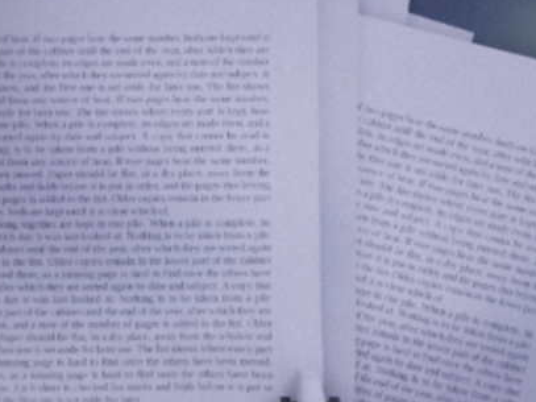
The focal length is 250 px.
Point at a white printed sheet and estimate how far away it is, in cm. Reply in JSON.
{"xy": [341, 241], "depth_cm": 10.0}
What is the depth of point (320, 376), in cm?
9.5
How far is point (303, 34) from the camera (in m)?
0.10
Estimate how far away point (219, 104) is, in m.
0.10
